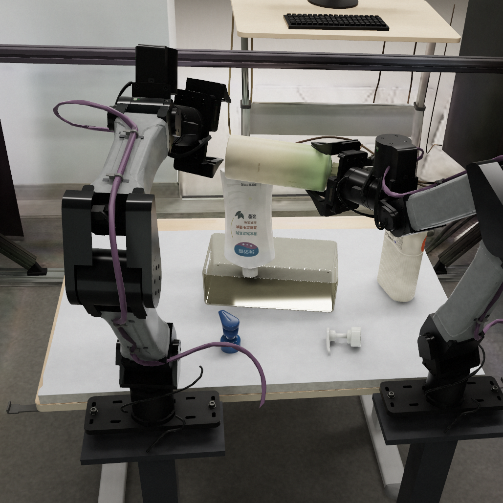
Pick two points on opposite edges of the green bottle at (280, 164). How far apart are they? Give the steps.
Real size ≈ 7.7 cm
Edge pixels: (278, 185), (284, 141)
Size in pixels = √((284 − 278)² + (185 − 141)²) = 44 px
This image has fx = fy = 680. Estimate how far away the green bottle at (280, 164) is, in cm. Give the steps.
Distance = focal length × real size / size in pixels = 680 × 7.7 / 44 = 119.0 cm
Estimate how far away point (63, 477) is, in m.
1.702
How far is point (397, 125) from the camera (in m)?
2.830
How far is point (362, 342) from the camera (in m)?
1.278
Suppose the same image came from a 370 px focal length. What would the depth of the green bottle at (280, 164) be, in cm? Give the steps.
Distance = focal length × real size / size in pixels = 370 × 7.7 / 44 = 64.8 cm
